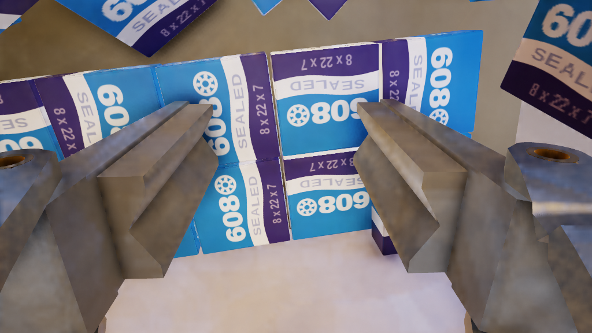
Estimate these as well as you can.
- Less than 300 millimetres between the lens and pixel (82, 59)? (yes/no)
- Yes
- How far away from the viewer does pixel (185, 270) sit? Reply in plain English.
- Looking through the camera, pixel (185, 270) is about 128 millimetres away.
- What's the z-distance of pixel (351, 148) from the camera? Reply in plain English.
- Measured from the camera, pixel (351, 148) is 124 millimetres away.
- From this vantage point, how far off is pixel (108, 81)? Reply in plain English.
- The range from the camera to pixel (108, 81) is 103 millimetres.
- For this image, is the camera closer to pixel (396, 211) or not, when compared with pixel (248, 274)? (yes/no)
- Yes
